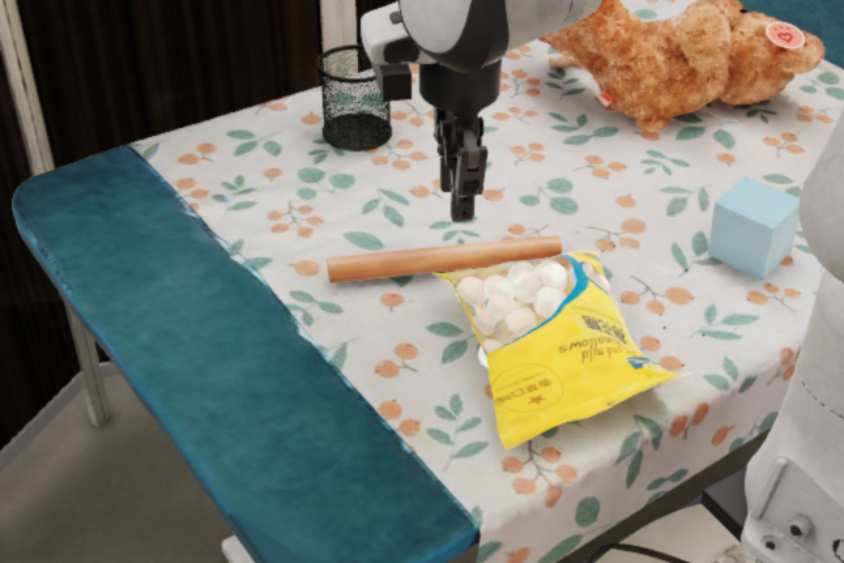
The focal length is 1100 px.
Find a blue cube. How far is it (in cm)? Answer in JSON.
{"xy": [763, 217], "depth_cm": 112.1}
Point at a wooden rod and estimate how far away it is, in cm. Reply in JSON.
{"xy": [357, 272], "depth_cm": 110.5}
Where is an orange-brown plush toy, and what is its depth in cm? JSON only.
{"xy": [698, 71], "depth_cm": 131.7}
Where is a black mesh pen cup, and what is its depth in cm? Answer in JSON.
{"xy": [354, 129], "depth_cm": 134.6}
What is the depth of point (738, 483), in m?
0.912
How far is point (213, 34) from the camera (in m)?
1.631
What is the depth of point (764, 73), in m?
1.382
